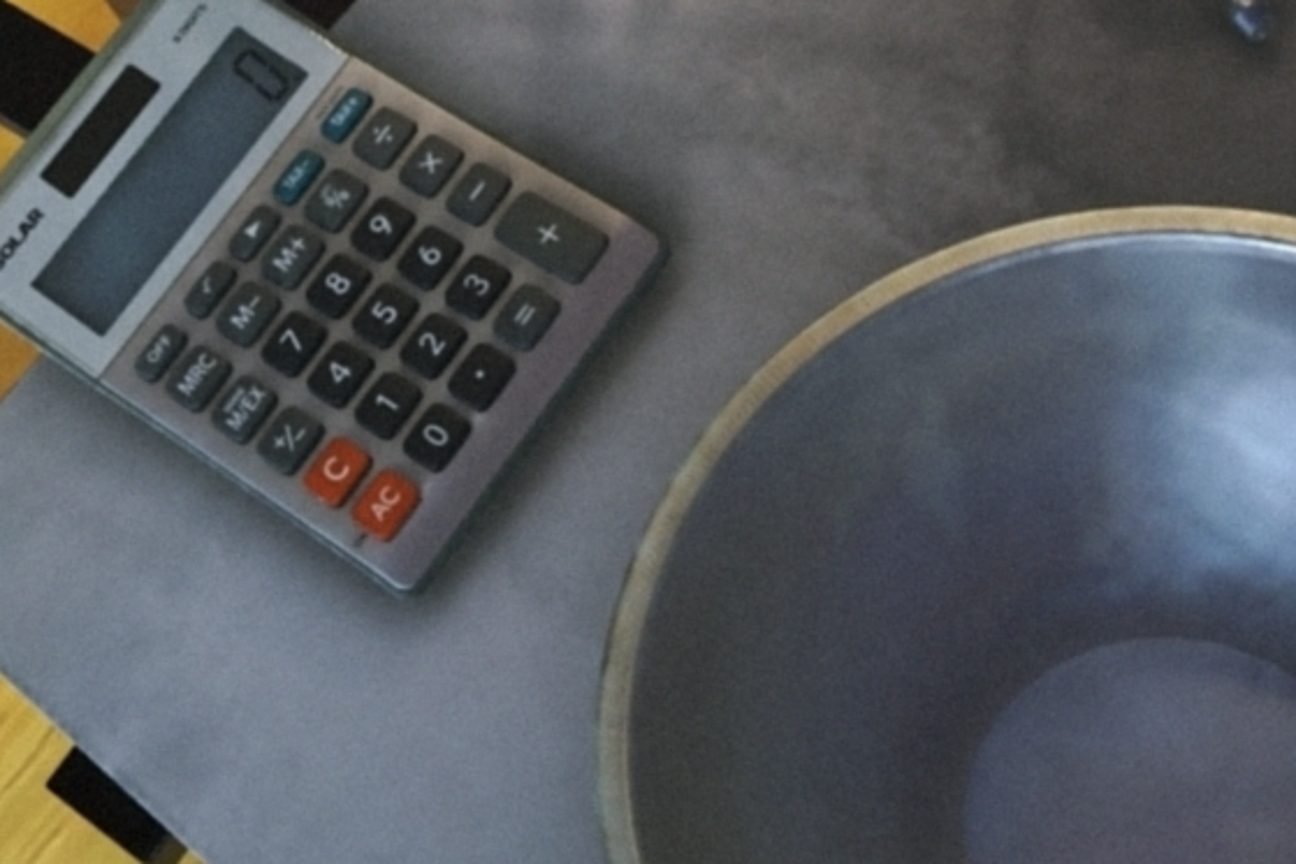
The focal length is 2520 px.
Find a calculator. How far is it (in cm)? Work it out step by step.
Location: (172, 195)
Edges: (176, 442), (421, 88)
Size in the image = √((421 − 176)² + (442 − 88)²) = 431 px
Actual size ≈ 10.2 cm
Distance = focal length × actual size / size in the image = 2520 × 10.2 / 431 = 59.6 cm
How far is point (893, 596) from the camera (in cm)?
50.8
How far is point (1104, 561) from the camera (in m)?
0.51
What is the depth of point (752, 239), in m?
0.57
